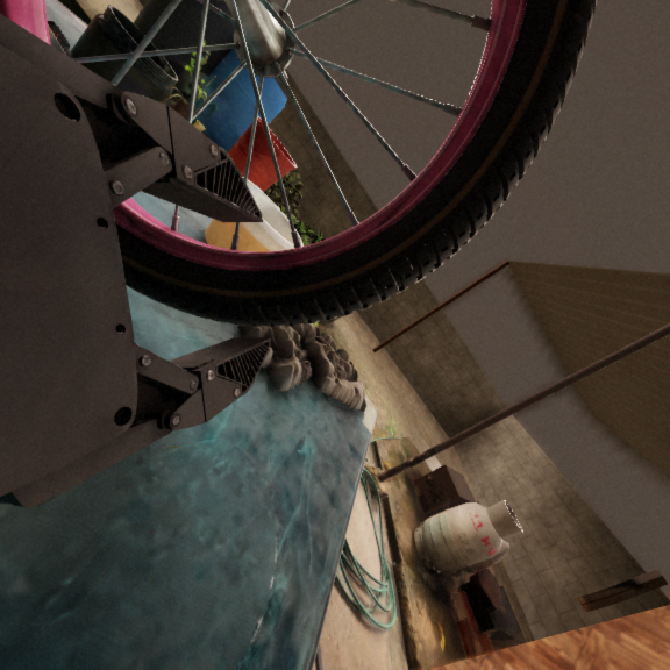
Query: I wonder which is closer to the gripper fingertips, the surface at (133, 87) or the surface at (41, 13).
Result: The surface at (41, 13)
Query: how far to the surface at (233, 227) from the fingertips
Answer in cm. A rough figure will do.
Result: 20 centimetres
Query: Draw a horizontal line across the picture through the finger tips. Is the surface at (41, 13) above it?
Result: Yes
